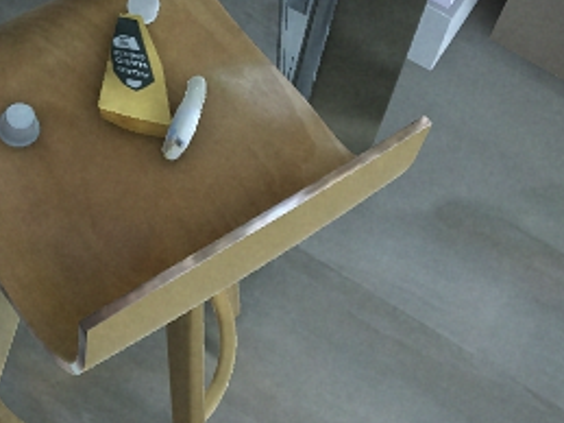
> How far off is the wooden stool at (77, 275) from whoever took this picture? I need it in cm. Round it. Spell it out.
One hundred twelve centimetres
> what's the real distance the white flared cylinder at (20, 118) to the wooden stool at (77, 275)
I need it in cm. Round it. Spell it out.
Fifteen centimetres
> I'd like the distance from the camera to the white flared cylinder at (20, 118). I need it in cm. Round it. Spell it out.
One hundred sixteen centimetres
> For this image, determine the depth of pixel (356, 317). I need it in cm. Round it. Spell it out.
One hundred eighty-one centimetres
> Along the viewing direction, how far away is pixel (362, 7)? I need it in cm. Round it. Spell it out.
One hundred forty-eight centimetres
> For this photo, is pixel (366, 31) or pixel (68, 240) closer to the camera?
Pixel (68, 240)
